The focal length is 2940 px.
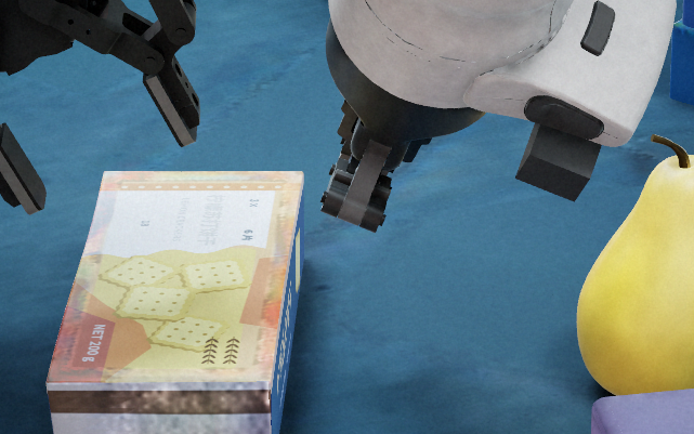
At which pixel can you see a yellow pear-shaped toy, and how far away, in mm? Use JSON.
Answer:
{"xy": [658, 260], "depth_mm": 1253}

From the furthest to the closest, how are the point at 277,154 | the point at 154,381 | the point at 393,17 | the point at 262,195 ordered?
the point at 277,154
the point at 262,195
the point at 154,381
the point at 393,17

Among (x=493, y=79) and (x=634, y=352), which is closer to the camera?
(x=493, y=79)

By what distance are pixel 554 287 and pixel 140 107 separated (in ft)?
0.972

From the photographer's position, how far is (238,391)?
1216 millimetres

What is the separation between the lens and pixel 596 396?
129.0 cm

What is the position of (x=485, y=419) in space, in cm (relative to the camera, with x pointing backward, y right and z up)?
(-127.4, 6.0, -8.8)

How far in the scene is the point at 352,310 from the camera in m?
1.365

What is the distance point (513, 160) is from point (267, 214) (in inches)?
7.83

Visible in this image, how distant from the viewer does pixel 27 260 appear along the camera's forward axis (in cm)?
141.5

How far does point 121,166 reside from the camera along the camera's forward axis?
4.947 feet

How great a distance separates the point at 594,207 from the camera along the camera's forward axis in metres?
1.458

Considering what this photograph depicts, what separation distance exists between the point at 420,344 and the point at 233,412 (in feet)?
0.467

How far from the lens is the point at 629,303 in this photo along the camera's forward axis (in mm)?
1255

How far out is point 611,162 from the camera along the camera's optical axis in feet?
4.931

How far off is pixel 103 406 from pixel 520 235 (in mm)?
289

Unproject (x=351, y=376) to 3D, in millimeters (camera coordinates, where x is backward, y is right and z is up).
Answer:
(-1310, 2, -71)

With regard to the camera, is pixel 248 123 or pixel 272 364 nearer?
pixel 272 364
